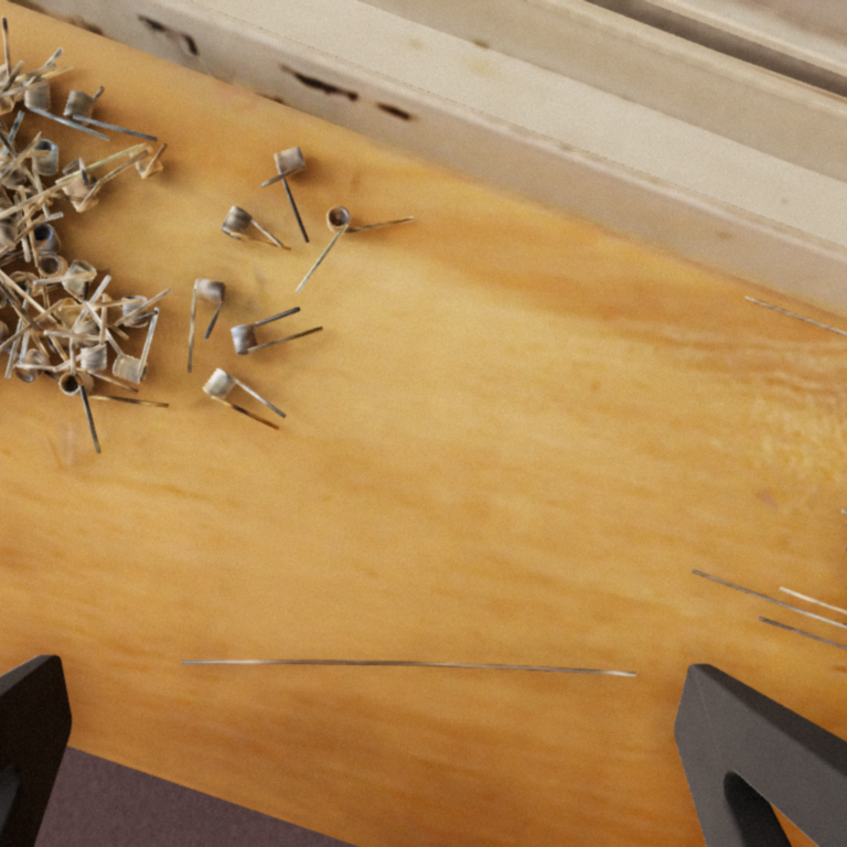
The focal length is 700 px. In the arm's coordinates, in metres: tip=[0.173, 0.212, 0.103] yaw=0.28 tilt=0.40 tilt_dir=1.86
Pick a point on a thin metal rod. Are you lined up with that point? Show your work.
Thin metal rod: at (479, 665)
Where the gripper would land: (377, 651)
Gap right in the picture: about 0.017 m
Gap up in the picture: about -0.002 m
Picture right, in the arm's axes = (cos(yaw), sin(yaw)) = (cos(0.28), sin(0.28)) = (0.961, 0.276)
Picture up, in the arm's axes = (-sin(yaw), cos(yaw)) = (-0.276, 0.961)
Move = gap right * picture right + gap up * picture up = 0.017 * (0.961, 0.276) + (-0.002) * (-0.276, 0.961) = (0.017, 0.003) m
Target = tip + move = (0.173, 0.212) + (0.017, 0.003) = (0.190, 0.215) m
Distance to move = sqrt(0.017^2 + 0.003^2) = 0.017 m
Lined up (within 0.02 m)? 0.017 < 0.02, so yes
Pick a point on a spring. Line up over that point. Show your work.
Spring: at (236, 215)
Where the gripper would land: (377, 651)
Gap right in the picture: about -0.027 m
Gap up in the picture: about 0.076 m
Picture right, in the arm's axes = (cos(yaw), sin(yaw)) = (cos(0.28), sin(0.28)) = (0.961, 0.276)
Picture up, in the arm's axes = (-sin(yaw), cos(yaw)) = (-0.276, 0.961)
Move = gap right * picture right + gap up * picture up = -0.027 * (0.961, 0.276) + 0.076 * (-0.276, 0.961) = (-0.047, 0.066) m
Target = tip + move = (0.173, 0.212) + (-0.047, 0.066) = (0.126, 0.278) m
Distance to move = sqrt((-0.047)^2 + 0.066^2) = 0.081 m
Lined up already (within 0.02 m)? 0.081 >= 0.02, so no
